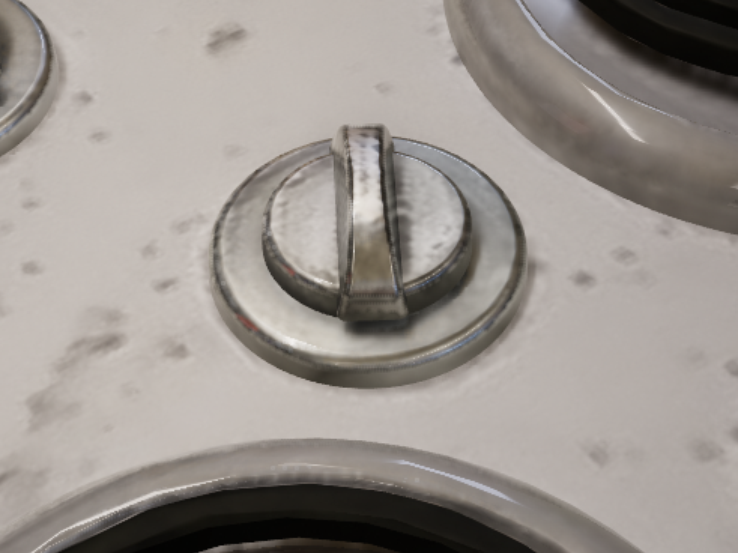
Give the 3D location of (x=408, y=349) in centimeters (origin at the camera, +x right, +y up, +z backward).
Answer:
(0.6, -1.1, -26.4)

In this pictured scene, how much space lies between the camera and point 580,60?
12.11 inches

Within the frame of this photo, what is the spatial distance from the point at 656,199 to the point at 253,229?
2.71 inches

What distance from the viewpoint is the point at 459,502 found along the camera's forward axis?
0.24 metres

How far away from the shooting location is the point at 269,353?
0.27 metres

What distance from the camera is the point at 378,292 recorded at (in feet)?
0.85

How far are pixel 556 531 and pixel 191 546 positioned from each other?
0.164 feet

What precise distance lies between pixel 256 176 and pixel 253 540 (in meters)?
0.08

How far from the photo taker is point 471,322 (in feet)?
0.88

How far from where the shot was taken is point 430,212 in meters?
0.28

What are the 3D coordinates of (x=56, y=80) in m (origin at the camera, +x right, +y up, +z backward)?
(-0.058, 0.036, -0.312)

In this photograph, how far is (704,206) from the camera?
11.25 inches

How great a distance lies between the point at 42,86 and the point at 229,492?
0.349 ft

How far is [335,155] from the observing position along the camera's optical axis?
11.09 inches

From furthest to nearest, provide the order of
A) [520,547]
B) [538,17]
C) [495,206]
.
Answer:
[538,17] > [495,206] > [520,547]

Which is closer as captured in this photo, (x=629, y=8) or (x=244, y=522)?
(x=244, y=522)

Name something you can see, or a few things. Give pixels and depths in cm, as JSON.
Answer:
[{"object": "hob knob", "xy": [359, 232], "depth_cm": 26.2}]

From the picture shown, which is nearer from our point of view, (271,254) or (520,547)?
(520,547)
